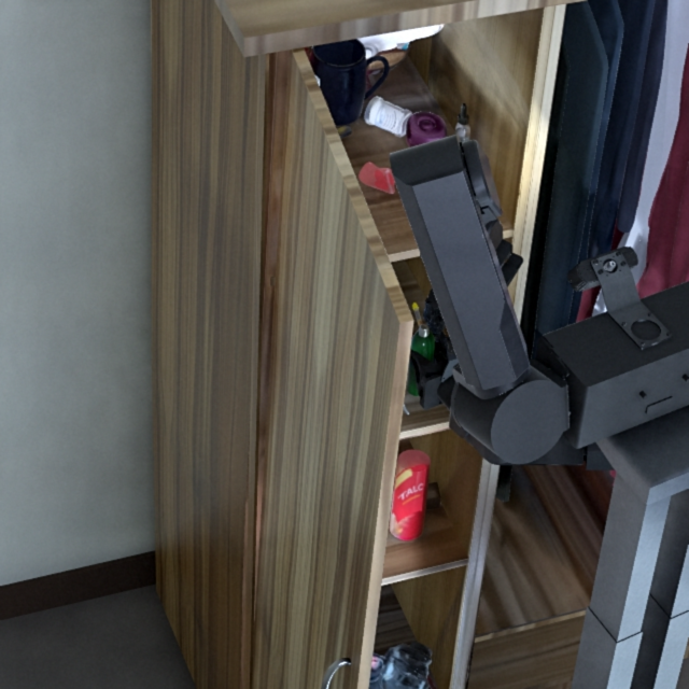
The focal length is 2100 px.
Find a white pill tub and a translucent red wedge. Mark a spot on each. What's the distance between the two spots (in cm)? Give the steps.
White pill tub: at (391, 113), depth: about 326.0 cm
Translucent red wedge: at (371, 171), depth: about 319.0 cm
Offset in the image plane: about 10.1 cm
Depth offset = 326.0 - 319.0 = 7.0 cm
Total distance = sqrt(offset in the image plane^2 + depth offset^2) = sqrt(10.1^2 + 7.0^2) = 12.3 cm
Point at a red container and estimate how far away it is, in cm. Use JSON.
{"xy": [405, 490], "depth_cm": 359.6}
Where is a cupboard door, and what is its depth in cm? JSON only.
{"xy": [321, 405], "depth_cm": 281.5}
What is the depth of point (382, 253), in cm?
244.4
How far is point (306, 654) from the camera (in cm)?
313.2
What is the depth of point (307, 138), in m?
2.698
